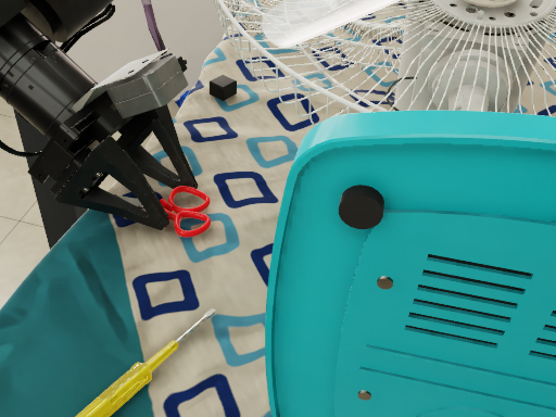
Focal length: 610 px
**Question:** How wide should I open the fingers to get around the small black box? Measure in inches.
**Answer:** 1.1

**Question:** Give me the depth of the small black box. Measure in inches.
**Answer:** 24.7

**Question:** Which is nearer to the camera, would you say: the red handled scissors or the yellow screwdriver?
**Answer:** yellow screwdriver

